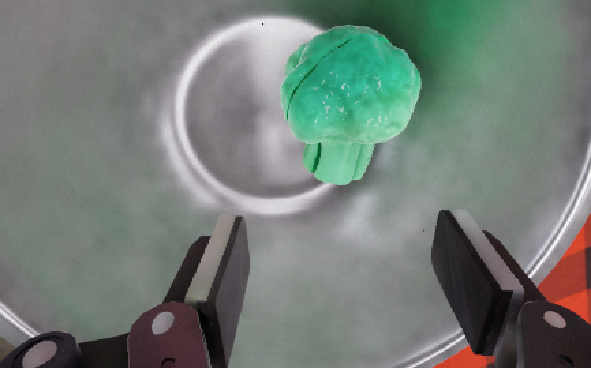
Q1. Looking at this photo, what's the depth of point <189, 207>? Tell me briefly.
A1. Around 174 millimetres.

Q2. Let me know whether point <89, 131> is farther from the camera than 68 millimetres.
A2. yes

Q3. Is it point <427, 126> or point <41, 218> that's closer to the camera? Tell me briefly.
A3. Point <41, 218>.

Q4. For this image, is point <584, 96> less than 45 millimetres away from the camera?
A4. no

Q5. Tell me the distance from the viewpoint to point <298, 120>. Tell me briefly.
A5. Estimated at 123 millimetres.

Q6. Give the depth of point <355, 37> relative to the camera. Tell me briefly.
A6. 120 millimetres from the camera.

